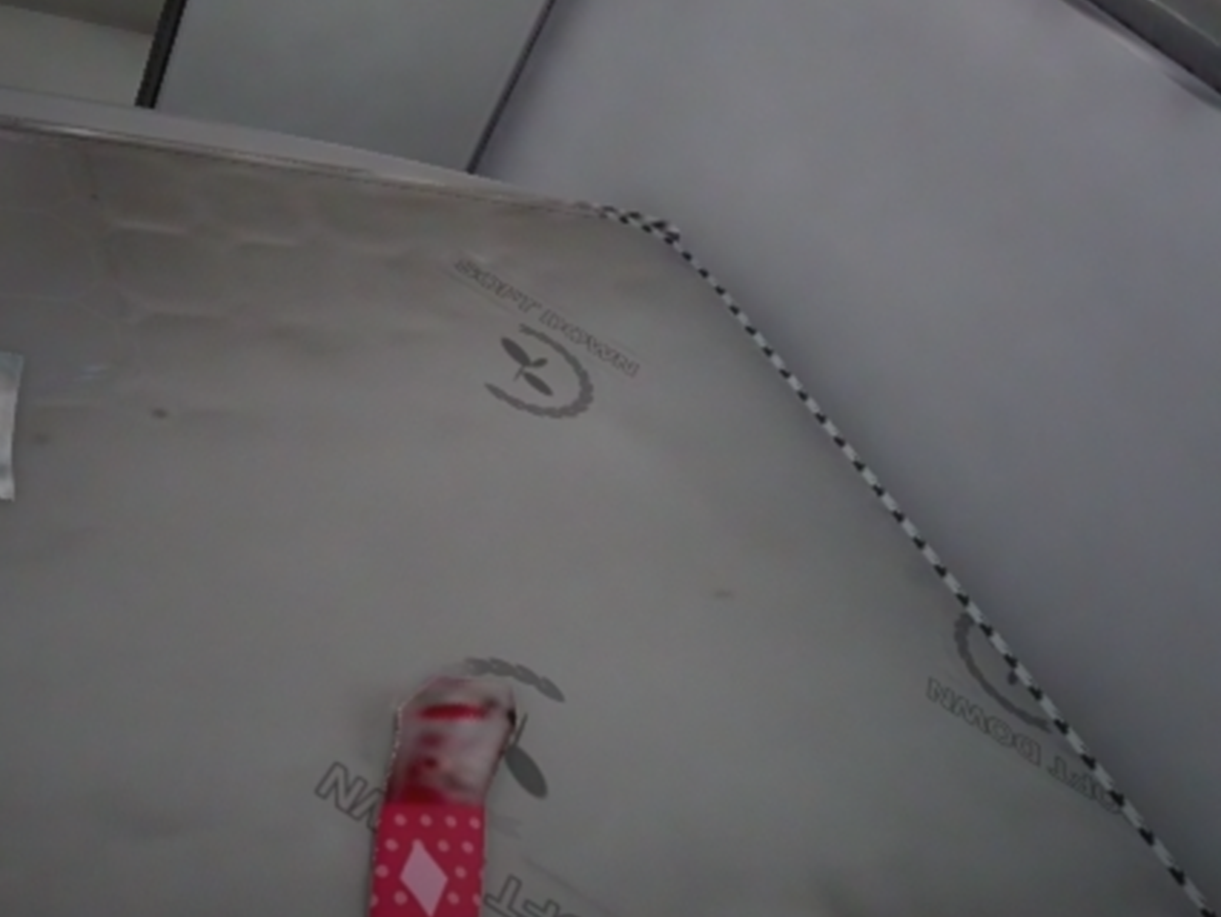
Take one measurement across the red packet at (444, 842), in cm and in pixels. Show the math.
Actual span ≈ 7.3 cm
Endpoints: (378, 831), (484, 849)
Span in the image = √((484 − 378)² + (849 − 831)²) = 108 px
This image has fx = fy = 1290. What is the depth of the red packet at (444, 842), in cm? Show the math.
Depth = focal length × actual span ÷ span in the image = 1290 × 7.3 ÷ 108 = 87.2 cm
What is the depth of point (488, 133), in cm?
214.4
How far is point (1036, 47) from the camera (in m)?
1.343
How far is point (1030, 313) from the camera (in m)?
1.330
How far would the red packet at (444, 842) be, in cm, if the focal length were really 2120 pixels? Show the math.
Depth = focal length × actual span ÷ span in the image = 2120 × 7.3 ÷ 108 = 143.3 cm
